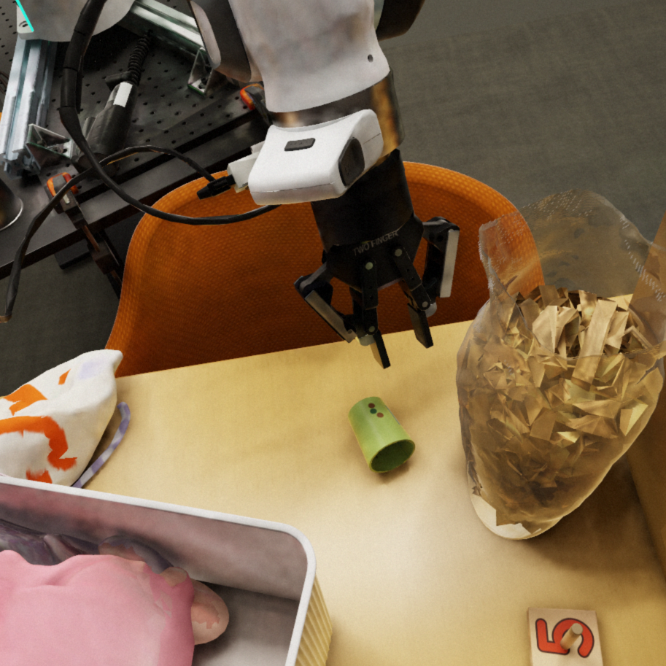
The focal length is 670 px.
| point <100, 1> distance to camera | 45.6 centimetres |
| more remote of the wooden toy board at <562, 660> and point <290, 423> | point <290, 423> |
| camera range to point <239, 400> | 65.7 centimetres |
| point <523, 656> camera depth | 49.4 centimetres |
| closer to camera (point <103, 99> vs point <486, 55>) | point <103, 99> |
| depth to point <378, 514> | 57.2 centimetres |
